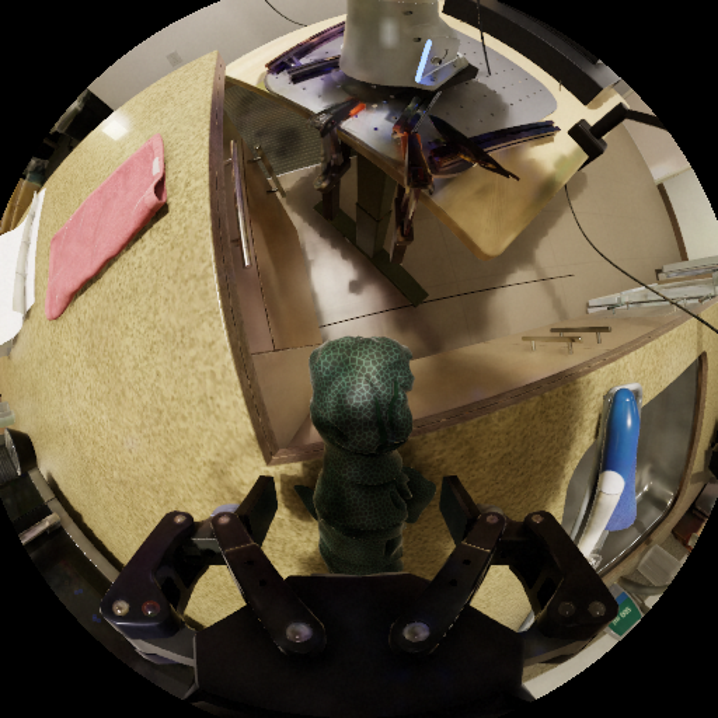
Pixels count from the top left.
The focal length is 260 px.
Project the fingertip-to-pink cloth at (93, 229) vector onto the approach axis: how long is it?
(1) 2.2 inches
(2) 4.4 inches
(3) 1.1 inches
1

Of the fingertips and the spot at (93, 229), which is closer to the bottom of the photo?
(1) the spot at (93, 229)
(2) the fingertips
2

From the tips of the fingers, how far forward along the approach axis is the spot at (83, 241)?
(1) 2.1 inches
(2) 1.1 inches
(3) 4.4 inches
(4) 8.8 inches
1

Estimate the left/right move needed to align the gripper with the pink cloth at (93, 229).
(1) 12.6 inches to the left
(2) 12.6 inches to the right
1

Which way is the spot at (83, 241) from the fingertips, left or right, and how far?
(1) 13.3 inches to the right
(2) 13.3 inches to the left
2

